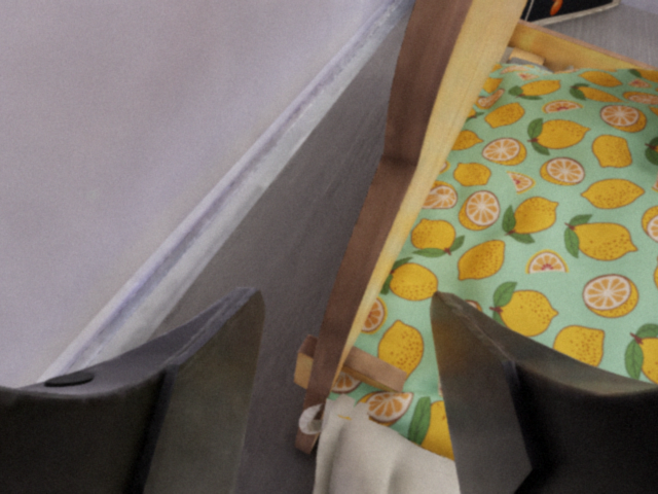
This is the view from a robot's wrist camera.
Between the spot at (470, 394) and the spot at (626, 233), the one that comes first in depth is the spot at (470, 394).
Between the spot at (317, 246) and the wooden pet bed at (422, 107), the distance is 25.6cm.
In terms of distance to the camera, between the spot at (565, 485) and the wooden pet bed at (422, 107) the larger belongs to the wooden pet bed at (422, 107).
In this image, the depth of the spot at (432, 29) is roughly 8.2cm.
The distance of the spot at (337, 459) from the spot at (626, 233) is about 15.1cm.
